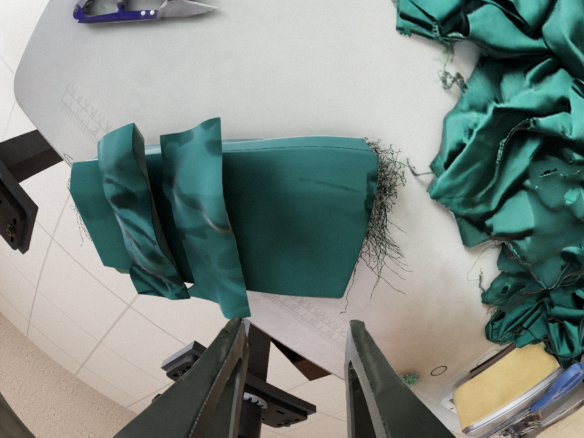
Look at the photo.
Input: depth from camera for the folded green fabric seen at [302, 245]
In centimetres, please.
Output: Roughly 15.3 cm from the viewpoint.
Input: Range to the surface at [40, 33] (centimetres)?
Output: 13.3 cm, roughly.
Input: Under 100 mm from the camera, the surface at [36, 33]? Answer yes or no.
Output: no
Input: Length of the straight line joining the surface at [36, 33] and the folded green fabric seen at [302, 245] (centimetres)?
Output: Approximately 29.2 cm.
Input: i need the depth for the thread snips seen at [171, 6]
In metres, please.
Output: Estimated at 0.135 m.
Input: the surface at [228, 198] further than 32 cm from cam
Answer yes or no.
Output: no
